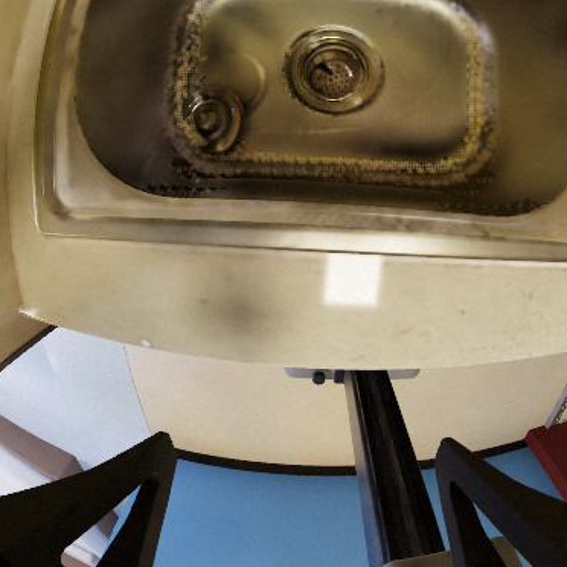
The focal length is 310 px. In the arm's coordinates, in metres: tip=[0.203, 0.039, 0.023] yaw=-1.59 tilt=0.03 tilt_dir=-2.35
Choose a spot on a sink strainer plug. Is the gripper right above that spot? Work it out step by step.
Sink strainer plug: at (211, 119)
Where the gripper would land: (307, 305)
Offset right in the picture ~ -0.114 m
Offset up in the picture ~ 0.149 m
Picture right, in the arm's axes = (cos(yaw), sin(yaw)) = (cos(-1.59), sin(-1.59)) = (-0.019, -1.000)
Picture up, in the arm's axes = (-sin(yaw), cos(yaw)) = (1.000, -0.019)
Move = offset right * picture right + offset up * picture up = -0.114 * (-0.019, -1.000) + 0.149 * (1.000, -0.019) = (0.151, 0.111) m
New position = tip + move = (0.203, 0.039) + (0.151, 0.111) = (0.354, 0.150) m
Distance to move = sqrt(0.151**2 + 0.111**2) = 0.187 m
Lined up (within 0.02 m)? 0.187 >= 0.02, so no
